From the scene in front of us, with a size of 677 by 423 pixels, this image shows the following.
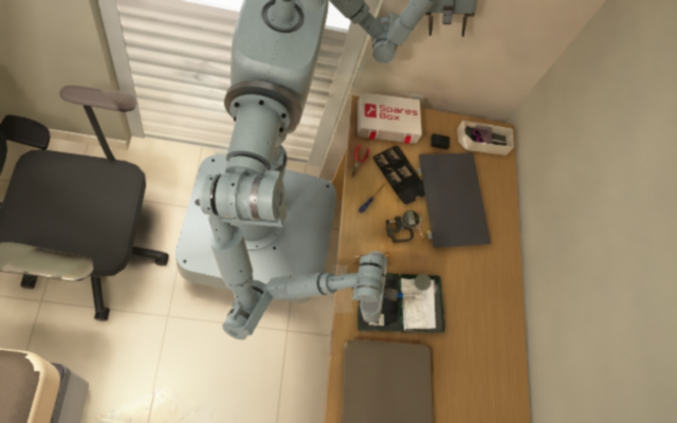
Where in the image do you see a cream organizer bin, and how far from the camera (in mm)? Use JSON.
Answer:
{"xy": [501, 150], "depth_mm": 2039}

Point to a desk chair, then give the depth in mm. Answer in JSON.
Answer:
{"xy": [63, 232], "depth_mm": 1984}

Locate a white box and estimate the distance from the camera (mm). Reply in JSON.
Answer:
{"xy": [406, 125], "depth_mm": 1969}

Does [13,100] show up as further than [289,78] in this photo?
Yes

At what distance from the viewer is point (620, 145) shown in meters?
1.49

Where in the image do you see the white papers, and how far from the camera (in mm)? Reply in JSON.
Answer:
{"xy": [416, 320], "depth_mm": 1749}

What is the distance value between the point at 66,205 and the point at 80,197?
5.6 centimetres

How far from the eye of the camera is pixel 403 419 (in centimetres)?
161.4

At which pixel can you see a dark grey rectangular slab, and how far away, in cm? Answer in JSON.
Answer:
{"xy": [446, 195], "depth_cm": 193.6}

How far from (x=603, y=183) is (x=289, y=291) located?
86.9cm

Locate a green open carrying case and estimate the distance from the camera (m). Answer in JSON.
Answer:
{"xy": [392, 313], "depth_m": 1.749}

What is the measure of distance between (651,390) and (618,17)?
97.4 cm

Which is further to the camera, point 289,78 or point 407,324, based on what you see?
point 407,324

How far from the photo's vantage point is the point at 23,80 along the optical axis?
7.365 ft

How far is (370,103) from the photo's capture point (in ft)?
6.49

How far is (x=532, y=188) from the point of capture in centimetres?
193.3

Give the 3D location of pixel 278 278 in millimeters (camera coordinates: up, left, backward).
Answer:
(-164, 146, -1431)

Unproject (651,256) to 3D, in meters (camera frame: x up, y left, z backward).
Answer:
(-0.101, -0.704, -1.319)

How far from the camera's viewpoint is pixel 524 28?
1.79 metres

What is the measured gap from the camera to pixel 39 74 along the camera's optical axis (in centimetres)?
219.9

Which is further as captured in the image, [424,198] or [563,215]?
[424,198]

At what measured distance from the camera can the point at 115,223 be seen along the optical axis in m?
2.03

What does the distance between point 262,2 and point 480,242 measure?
3.429ft
